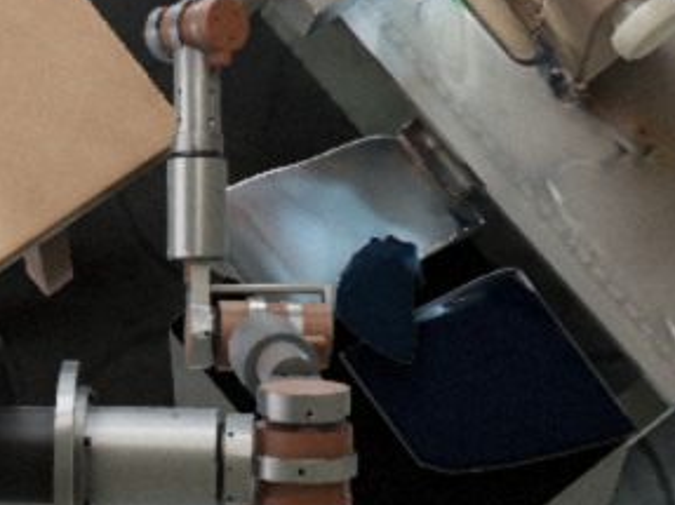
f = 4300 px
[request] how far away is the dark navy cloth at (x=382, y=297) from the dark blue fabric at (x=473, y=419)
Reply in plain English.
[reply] Roughly 0.16 meters in a straight line.
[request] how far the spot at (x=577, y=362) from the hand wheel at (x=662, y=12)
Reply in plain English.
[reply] About 0.42 meters.
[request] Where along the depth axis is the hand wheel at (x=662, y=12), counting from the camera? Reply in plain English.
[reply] That's 4.26 meters.
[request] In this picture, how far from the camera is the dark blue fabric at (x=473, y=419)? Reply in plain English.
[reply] Roughly 4.45 meters from the viewpoint.
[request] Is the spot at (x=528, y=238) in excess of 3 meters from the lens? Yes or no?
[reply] yes
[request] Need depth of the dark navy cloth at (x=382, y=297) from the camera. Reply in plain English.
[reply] 4.42 meters, roughly.
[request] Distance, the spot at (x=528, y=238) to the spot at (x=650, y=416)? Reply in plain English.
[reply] They're about 0.72 meters apart.
